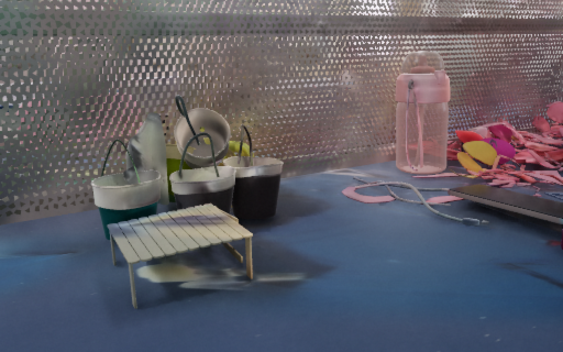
### does the green white pail at (129, 204) exceed 0.4 meters in distance from the camera
Reply YES or NO.
YES

### Which is the more faraway one, the spot at (508, 133) or the slatted toy table at (157, 240)? Answer in a sentence.
Comparing the slatted toy table at (157, 240) and the spot at (508, 133), the more distant object is the spot at (508, 133).

### Compared with the spot at (164, 248), is the pink water bottle at (437, 135) farther from the camera? Reply YES or NO.
YES

### Does the spot at (499, 205) or the spot at (378, 197) sit farther from the camera? Answer in a sentence.
Comparing the spot at (499, 205) with the spot at (378, 197), the object at greater depth is the spot at (378, 197).

### Is the black smartphone at (486, 191) or is the spot at (156, 187) the farther one from the camera? Answer in a sentence.
Of the black smartphone at (486, 191) and the spot at (156, 187), the more distant from the viewpoint is the black smartphone at (486, 191).

### Can you tell how far the spot at (223, 128) is from the camera? Answer in a sentence.
The spot at (223, 128) is at a depth of 0.624 meters.

### If I'm looking through this camera, how far away is the spot at (208, 235)? Answer in a sentence.
The spot at (208, 235) lies at roughly 0.441 meters from the camera.

